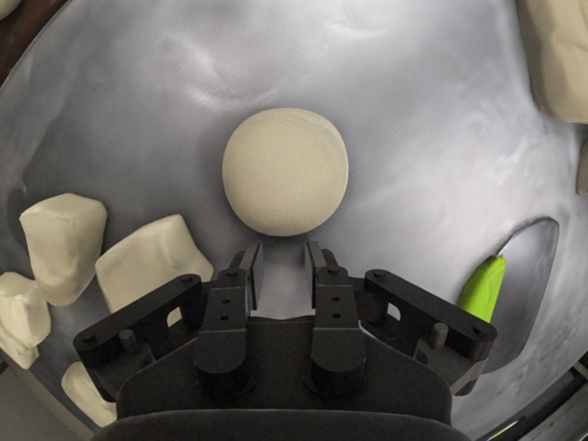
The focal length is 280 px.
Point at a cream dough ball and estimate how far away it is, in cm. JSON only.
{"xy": [265, 182], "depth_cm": 11.2}
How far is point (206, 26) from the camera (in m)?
0.126
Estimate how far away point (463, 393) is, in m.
0.066
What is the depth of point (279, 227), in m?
0.127
